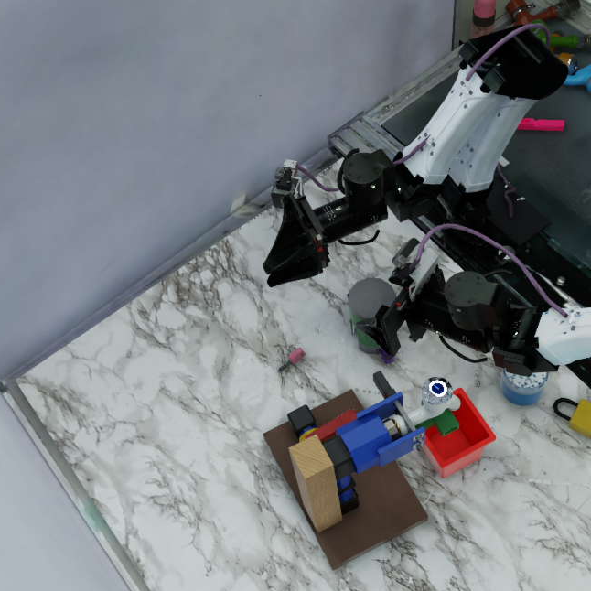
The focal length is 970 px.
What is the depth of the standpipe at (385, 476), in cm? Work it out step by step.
Real size ~ 22.7 cm
Endpoints: (342, 393), (412, 528)
Apparent size = sqrt((412 - 342)**2 + (528 - 393)**2) = 152 px
Depth = focal length * real size / apparent size = 970 * 22.7 / 152 = 144.9 cm
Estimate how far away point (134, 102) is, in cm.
140.5
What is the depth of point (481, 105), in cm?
135.2
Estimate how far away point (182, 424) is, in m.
1.530
